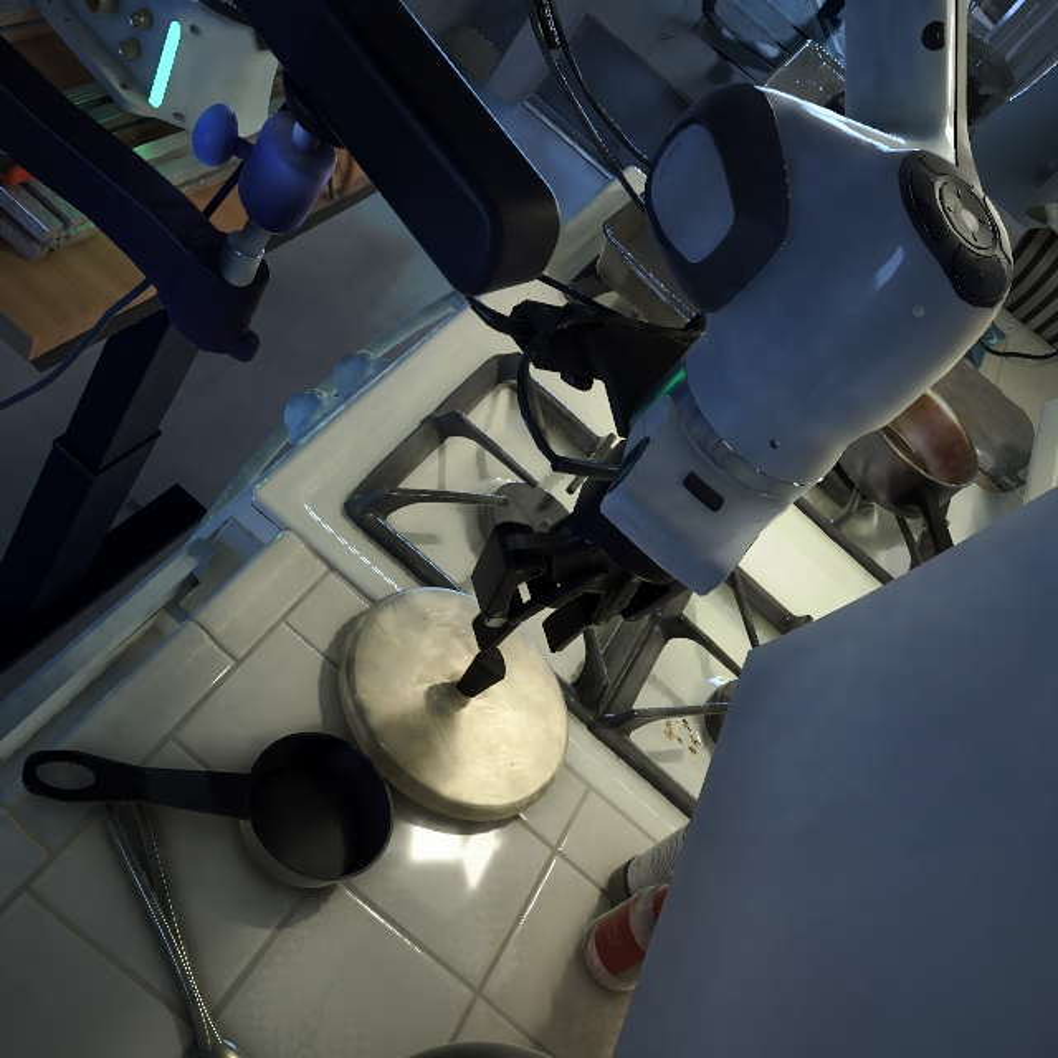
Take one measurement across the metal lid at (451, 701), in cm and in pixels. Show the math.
Actual span ≈ 16.0 cm
Opposite edges: (363, 613), (545, 795)
Span in the image = √((545 − 363)² + (795 − 613)²) = 257 px
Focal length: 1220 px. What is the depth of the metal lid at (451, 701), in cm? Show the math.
Distance from the camera = focal length × actual span / span in the image = 1220 × 16.0 / 257 = 76.0 cm
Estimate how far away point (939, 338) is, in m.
0.489
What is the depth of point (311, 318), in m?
2.350
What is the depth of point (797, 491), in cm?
56.6
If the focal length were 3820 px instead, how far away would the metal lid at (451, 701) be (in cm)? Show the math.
Distance from the camera = focal length × actual span / span in the image = 3820 × 16.0 / 257 = 237.8 cm
